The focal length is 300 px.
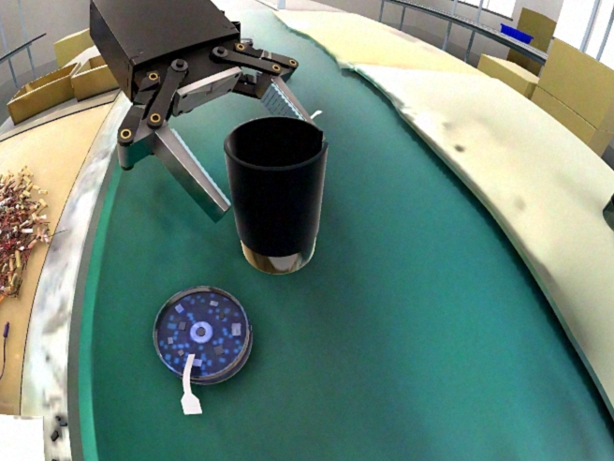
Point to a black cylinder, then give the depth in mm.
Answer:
(267,226), 179 mm

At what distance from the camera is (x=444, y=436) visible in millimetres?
145

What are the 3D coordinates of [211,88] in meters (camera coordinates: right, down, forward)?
(-0.070, -0.101, 0.189)

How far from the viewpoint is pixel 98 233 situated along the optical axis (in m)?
0.241

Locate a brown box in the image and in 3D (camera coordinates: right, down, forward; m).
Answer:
(31, 93), at (-0.552, -0.258, 0.359)

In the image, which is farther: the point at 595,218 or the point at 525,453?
the point at 595,218

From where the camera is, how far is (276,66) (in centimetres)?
20.4

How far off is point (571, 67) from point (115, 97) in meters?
1.876

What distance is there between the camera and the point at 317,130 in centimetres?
17.8

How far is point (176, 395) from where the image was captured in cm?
15.9

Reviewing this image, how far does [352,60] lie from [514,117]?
1.181 feet

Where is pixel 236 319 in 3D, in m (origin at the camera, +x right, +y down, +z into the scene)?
(-0.046, 0.058, 0.183)

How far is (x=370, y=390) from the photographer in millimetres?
169

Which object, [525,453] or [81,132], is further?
[81,132]

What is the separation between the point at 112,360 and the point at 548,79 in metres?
1.956

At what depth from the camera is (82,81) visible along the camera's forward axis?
389 millimetres

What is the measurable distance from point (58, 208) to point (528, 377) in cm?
46.0

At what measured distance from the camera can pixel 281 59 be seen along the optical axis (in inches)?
8.21
